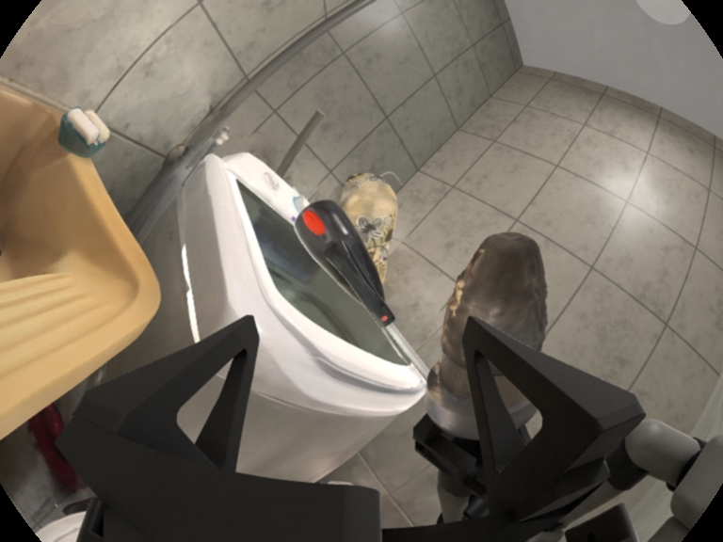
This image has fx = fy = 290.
The point at (319, 326) has a depth from the camera of 34 centimetres.
The sideways correction needed to align the end effector with the point at (319, 326) is 5 centimetres left.
Only counting the approach direction, the point at (508, 320) is forward of the fingertip plane by 3 centimetres.
